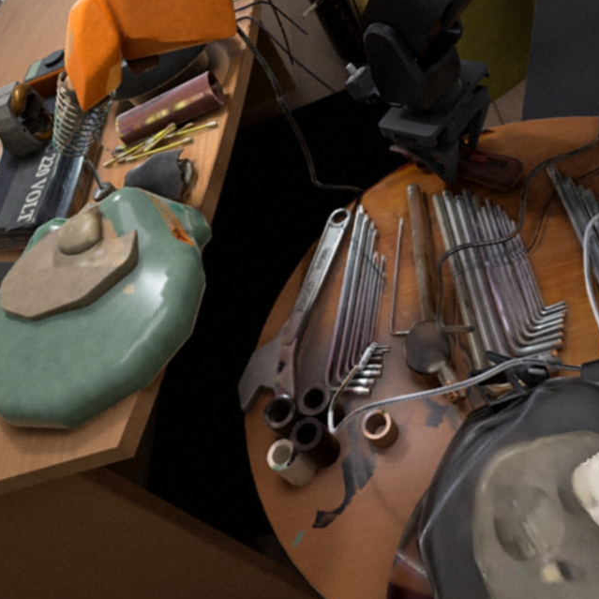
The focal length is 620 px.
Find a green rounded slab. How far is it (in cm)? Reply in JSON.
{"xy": [121, 295], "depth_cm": 43.7}
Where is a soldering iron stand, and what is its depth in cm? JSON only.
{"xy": [97, 197], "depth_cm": 55.5}
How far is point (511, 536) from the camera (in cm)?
34.9
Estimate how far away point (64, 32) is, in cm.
93.6
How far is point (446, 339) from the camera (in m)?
0.510
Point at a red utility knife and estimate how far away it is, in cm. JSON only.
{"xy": [479, 168], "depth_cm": 61.9}
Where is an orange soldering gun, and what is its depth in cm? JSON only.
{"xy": [147, 18], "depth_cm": 43.5}
